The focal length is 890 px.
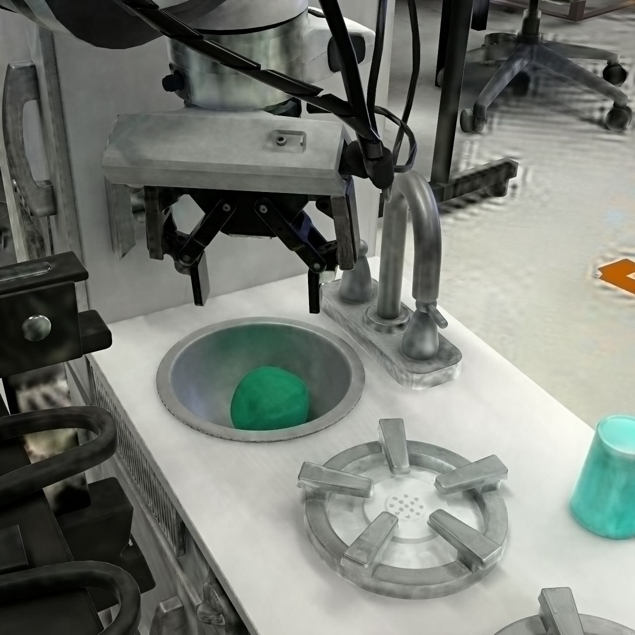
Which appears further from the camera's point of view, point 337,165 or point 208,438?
point 208,438

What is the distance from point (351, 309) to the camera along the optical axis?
77.2cm

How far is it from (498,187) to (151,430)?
5.163 feet

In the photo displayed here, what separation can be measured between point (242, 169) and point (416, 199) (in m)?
0.18

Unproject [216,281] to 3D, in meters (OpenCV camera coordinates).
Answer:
(-0.092, -0.033, 0.803)

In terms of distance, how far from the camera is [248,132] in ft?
1.62

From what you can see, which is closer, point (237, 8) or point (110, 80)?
point (237, 8)

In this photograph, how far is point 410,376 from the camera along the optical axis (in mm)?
698

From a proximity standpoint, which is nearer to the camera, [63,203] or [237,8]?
[237,8]

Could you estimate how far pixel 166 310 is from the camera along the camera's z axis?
2.589ft

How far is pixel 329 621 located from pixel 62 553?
320 mm

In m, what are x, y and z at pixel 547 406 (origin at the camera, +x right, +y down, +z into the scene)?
(0.178, 0.069, 0.689)

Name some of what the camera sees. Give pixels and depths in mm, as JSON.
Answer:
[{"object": "sink faucet", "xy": [418, 203], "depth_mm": 624}, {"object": "faucet handle", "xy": [425, 347], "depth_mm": 704}, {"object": "grey sink bowl", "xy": [220, 364], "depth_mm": 770}, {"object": "chair", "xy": [496, 84], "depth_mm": 2445}]

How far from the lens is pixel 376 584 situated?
528mm

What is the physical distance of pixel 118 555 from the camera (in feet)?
1.02

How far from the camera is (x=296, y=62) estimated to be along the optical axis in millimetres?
528

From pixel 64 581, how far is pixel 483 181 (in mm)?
1910

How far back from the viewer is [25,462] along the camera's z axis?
0.25m
